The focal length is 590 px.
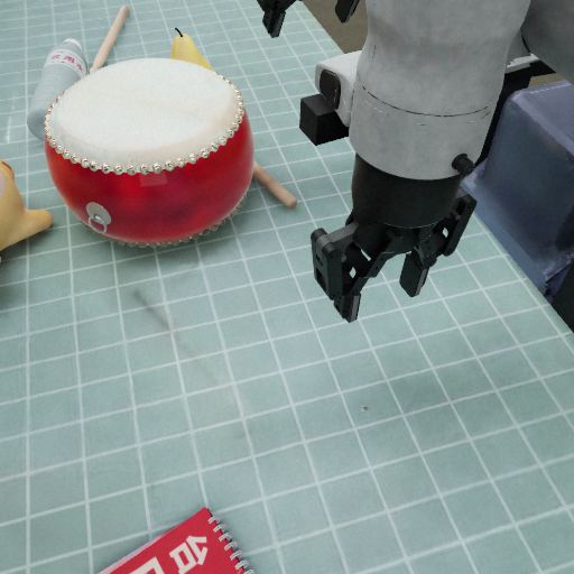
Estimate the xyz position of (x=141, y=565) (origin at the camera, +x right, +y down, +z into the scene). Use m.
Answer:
(-0.113, 0.216, 0.460)

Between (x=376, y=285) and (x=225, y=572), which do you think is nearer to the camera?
(x=225, y=572)

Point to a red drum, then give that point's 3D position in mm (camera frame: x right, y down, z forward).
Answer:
(157, 135), at (-136, -159, 621)

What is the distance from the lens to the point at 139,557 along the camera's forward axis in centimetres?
46.3

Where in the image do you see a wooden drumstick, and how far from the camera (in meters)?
(277, 192), 0.747 meters

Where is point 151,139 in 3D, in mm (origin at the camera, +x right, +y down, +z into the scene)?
(-140, -153, 615)

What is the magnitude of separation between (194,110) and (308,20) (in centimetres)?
54.0

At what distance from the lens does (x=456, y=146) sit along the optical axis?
1.155ft

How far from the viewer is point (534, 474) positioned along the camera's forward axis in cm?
51.9

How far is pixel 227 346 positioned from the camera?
60.8 cm

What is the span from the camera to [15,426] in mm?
551

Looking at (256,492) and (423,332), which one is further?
(423,332)

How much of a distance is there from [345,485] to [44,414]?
11.35 inches

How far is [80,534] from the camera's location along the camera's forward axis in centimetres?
48.8

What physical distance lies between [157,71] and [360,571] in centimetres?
57.8

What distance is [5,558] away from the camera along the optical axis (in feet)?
1.560

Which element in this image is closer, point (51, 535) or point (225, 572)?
point (225, 572)

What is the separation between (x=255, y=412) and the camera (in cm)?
56.1

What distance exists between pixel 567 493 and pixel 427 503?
0.122 m
